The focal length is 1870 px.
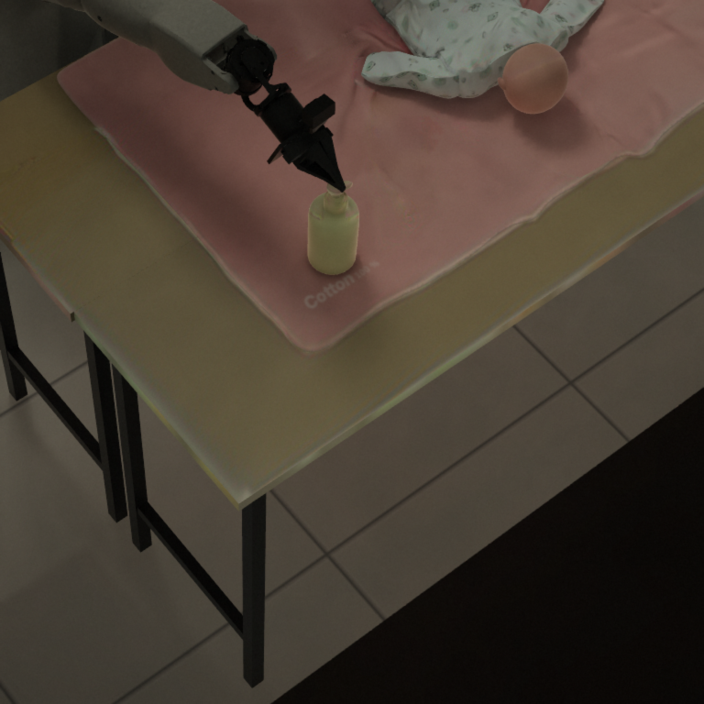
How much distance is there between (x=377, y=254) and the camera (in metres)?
2.816

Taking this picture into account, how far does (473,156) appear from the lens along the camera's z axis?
2.927m

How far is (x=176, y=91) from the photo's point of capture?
2972mm

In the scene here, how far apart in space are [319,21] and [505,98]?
0.336 meters

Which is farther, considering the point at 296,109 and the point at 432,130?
the point at 432,130

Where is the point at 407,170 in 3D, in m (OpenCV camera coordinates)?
(0.086, -0.281, 2.906)

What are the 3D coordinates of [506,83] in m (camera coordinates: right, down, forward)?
(0.240, -0.417, 2.910)

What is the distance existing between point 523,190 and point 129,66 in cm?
66.3

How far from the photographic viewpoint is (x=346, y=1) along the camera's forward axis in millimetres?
3093

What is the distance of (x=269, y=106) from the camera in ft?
8.693

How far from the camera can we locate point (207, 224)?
283.3 cm

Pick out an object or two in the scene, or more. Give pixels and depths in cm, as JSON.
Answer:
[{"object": "pump bottle", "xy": [330, 230], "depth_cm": 269.5}]

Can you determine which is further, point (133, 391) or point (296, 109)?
point (133, 391)

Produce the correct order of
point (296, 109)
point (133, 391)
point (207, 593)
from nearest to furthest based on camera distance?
point (296, 109)
point (133, 391)
point (207, 593)

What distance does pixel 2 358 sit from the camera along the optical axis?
3433 millimetres

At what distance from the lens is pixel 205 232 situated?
282.4cm

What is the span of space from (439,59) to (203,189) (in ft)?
1.433
